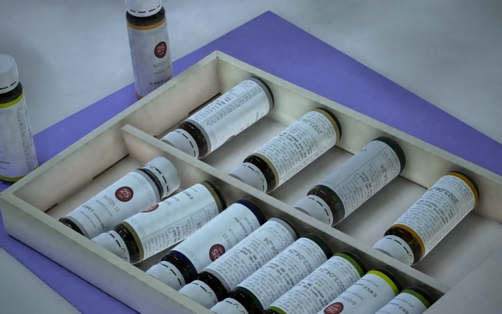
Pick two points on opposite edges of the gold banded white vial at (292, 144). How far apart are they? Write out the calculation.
True size ~ 2.4 cm
Edge pixels: (282, 131), (307, 164)
Size in pixels = sqrt((307 - 282)**2 + (164 - 131)**2) = 41 px
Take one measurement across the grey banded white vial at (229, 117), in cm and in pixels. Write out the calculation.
True size ~ 2.4 cm
Edge pixels: (216, 99), (239, 132)
Size in pixels = sqrt((239 - 216)**2 + (132 - 99)**2) = 40 px
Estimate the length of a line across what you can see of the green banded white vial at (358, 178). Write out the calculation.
True size ~ 2.4 cm
Edge pixels: (345, 161), (372, 195)
Size in pixels = sqrt((372 - 345)**2 + (195 - 161)**2) = 43 px
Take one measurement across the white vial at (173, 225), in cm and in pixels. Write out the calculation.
True size ~ 2.4 cm
Edge pixels: (161, 201), (181, 240)
Size in pixels = sqrt((181 - 161)**2 + (240 - 201)**2) = 44 px
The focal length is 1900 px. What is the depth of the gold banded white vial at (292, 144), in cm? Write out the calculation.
Depth = focal length * true size / size in pixels = 1900 * 2.4 / 41 = 111.2 cm
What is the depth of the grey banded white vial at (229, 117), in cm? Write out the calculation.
Depth = focal length * true size / size in pixels = 1900 * 2.4 / 40 = 114.0 cm
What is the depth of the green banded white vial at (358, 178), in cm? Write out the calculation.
Depth = focal length * true size / size in pixels = 1900 * 2.4 / 43 = 106.0 cm
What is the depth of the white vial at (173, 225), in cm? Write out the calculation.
Depth = focal length * true size / size in pixels = 1900 * 2.4 / 44 = 103.6 cm
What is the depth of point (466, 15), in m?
1.218
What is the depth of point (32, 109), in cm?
117.4
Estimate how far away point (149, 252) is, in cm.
103.3
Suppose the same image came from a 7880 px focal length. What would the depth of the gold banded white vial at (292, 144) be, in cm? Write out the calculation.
Depth = focal length * true size / size in pixels = 7880 * 2.4 / 41 = 461.3 cm
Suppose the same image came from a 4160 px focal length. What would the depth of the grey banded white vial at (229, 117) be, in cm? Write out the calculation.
Depth = focal length * true size / size in pixels = 4160 * 2.4 / 40 = 249.6 cm
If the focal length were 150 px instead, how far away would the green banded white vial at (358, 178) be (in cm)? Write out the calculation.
Depth = focal length * true size / size in pixels = 150 * 2.4 / 43 = 8.4 cm
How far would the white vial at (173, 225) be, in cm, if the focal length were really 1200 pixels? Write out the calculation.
Depth = focal length * true size / size in pixels = 1200 * 2.4 / 44 = 65.5 cm
